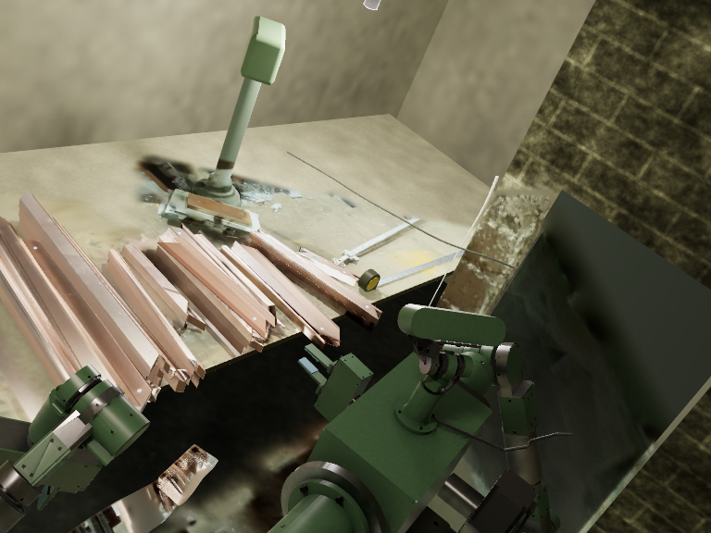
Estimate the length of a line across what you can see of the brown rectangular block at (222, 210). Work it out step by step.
True span ≈ 18.5 cm
Opposite edges: (188, 199), (251, 220)
Apparent span = √((251 - 188)² + (220 - 199)²) = 66 px
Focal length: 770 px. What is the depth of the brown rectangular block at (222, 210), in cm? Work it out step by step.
Distance from the camera = focal length × true span / apparent span = 770 × 18.5 / 66 = 215.8 cm
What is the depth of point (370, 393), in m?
1.154
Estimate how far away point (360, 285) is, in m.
2.136
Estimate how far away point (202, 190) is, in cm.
221.6
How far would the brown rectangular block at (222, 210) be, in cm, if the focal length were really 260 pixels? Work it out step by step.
Distance from the camera = focal length × true span / apparent span = 260 × 18.5 / 66 = 72.9 cm
